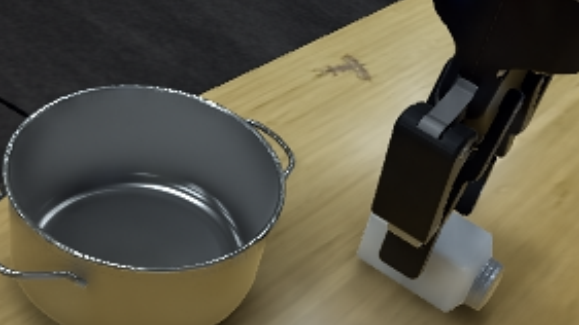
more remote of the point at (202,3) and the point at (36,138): the point at (202,3)
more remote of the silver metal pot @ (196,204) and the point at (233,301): the silver metal pot @ (196,204)
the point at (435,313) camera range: 45 cm
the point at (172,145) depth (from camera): 47 cm
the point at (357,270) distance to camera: 47 cm
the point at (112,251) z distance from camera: 44 cm
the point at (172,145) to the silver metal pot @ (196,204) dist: 3 cm
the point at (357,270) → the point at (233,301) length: 8 cm
